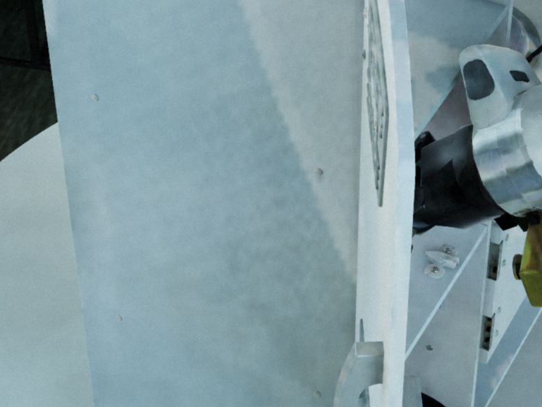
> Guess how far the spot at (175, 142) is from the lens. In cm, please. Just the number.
128
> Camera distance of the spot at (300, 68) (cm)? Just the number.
117
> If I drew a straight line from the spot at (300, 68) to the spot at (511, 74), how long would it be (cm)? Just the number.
18
